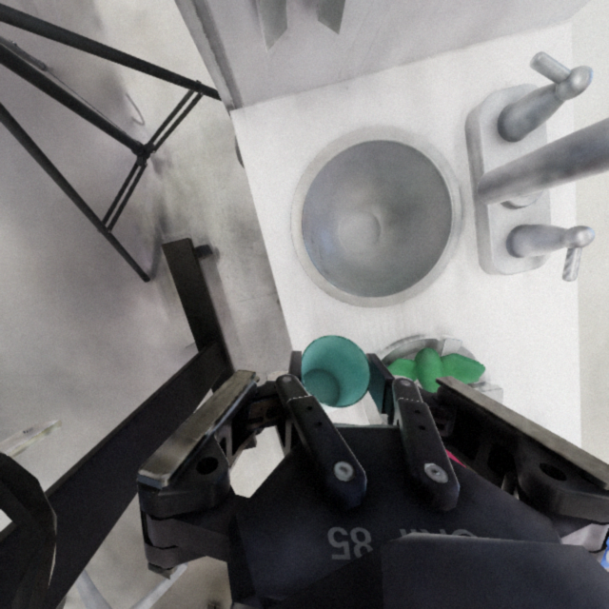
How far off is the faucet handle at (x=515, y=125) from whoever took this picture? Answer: 186 millimetres
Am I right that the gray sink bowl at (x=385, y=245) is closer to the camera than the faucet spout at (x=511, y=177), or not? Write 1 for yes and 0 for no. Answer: 0
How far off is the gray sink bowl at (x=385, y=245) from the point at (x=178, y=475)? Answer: 284 millimetres
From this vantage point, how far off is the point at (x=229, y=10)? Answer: 129 millimetres
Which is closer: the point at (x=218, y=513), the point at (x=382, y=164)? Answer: the point at (x=218, y=513)
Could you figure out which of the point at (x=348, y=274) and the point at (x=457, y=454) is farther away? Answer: the point at (x=348, y=274)
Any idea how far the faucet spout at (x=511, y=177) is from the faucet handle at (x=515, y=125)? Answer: 124 millimetres
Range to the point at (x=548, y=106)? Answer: 166 millimetres
